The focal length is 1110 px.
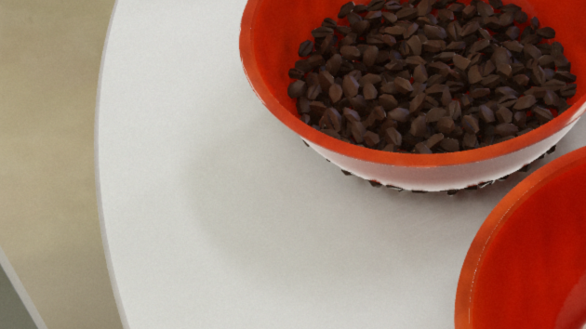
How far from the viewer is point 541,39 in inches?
19.77

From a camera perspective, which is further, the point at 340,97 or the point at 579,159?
the point at 340,97

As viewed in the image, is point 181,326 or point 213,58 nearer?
point 181,326

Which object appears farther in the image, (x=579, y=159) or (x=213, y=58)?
(x=213, y=58)

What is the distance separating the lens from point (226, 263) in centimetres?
46.3

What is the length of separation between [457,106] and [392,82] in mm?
33

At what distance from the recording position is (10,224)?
146.6cm

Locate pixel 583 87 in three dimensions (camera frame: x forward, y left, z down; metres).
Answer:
(0.468, -0.124, -0.033)

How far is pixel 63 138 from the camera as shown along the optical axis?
1.554 meters

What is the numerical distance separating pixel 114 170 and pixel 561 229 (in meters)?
0.205

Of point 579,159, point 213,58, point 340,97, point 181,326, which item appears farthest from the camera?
point 213,58

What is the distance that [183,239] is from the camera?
47.5cm

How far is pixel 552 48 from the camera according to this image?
49.4 cm

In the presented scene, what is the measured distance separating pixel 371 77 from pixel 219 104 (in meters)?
0.078

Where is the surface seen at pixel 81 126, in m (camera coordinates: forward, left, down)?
(1.564, 0.290, -0.052)

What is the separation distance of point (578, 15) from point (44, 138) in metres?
1.170

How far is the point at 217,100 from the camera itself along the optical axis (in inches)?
20.71

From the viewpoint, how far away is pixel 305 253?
0.461 m

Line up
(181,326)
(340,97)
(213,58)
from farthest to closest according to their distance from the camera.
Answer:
(213,58) → (340,97) → (181,326)

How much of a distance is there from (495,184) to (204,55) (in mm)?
163

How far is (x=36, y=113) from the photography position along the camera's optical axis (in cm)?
159.3

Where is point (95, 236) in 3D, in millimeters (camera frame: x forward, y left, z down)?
(1432, 248, 91)

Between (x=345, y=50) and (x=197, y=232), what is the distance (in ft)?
0.344
